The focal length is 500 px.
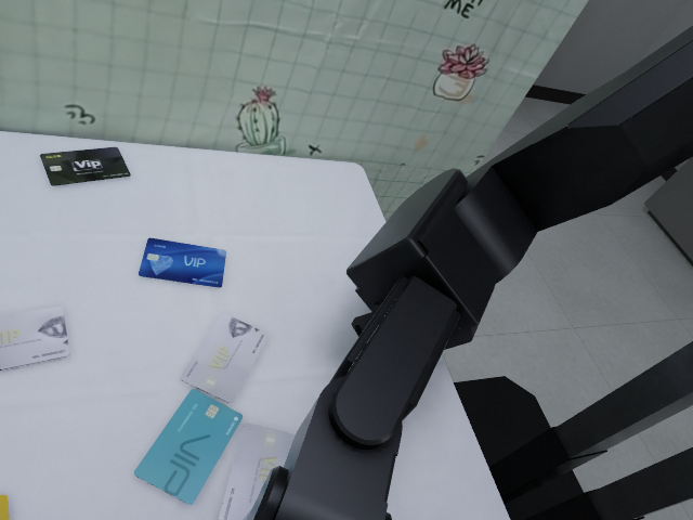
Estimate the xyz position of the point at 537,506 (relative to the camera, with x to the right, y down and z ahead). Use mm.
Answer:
(403, 519, 1050)

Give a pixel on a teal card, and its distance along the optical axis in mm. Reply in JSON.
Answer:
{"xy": [173, 468], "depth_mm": 413}

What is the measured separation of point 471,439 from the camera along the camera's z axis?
524 mm

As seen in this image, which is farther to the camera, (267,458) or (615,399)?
(615,399)

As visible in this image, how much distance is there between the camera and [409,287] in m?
0.384

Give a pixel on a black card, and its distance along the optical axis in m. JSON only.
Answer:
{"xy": [109, 164], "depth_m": 0.605}

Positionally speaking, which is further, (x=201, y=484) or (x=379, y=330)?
(x=201, y=484)

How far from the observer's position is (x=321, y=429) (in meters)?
0.296

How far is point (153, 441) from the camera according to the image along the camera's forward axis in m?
0.423

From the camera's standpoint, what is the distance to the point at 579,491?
3.628 ft

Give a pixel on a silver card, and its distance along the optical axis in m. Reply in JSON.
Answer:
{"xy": [229, 346], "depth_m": 0.500}

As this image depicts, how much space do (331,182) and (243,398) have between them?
35.7 cm

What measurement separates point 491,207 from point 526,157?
5.7 cm

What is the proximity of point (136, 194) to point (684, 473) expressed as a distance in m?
0.719

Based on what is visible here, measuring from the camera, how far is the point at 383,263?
1.352 feet

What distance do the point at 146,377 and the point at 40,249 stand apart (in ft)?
0.590

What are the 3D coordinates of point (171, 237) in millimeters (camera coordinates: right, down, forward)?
(-199, -25, 567)

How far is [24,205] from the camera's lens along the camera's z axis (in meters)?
0.532

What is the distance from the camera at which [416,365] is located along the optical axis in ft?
1.103

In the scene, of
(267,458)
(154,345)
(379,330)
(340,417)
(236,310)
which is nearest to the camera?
(340,417)

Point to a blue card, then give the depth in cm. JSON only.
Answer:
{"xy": [211, 272], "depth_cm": 55.1}
